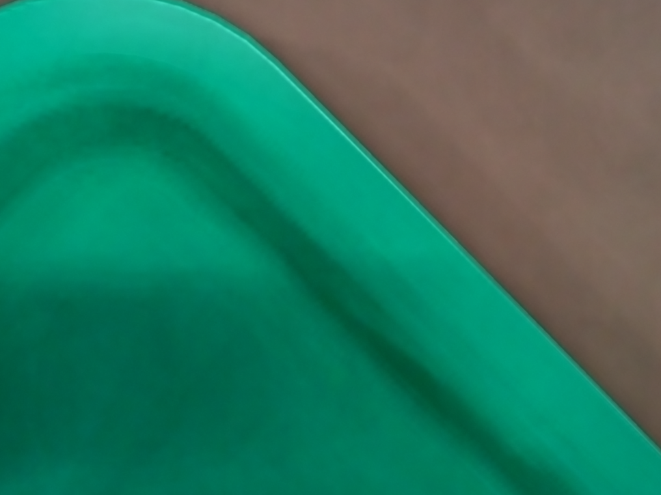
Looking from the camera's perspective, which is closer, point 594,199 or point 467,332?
point 467,332

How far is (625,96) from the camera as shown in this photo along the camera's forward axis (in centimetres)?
17.4

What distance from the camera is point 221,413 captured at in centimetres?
16.7

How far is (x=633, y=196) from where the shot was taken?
6.95 inches

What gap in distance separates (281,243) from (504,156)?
0.143 feet

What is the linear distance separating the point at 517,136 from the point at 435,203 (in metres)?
0.019

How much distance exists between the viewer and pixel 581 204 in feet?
0.576

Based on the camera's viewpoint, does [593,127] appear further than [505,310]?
Yes

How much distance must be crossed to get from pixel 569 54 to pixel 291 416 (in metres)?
0.079

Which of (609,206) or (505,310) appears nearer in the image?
(505,310)

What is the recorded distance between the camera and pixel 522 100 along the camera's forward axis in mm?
171

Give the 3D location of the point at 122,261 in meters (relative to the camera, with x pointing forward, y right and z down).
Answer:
(0.161, -0.034, 0.002)

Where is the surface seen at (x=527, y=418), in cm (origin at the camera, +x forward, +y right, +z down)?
(15.5, 3.1, 2.7)

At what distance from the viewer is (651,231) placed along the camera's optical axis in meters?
0.178

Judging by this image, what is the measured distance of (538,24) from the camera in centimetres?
17.0

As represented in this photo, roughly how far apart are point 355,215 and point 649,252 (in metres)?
0.063

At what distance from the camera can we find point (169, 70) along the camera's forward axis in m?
0.139

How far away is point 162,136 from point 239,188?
0.047 ft

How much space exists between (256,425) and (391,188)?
5.0cm

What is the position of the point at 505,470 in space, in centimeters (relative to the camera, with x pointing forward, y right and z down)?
(17.1, 3.0, 3.8)

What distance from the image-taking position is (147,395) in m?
0.165
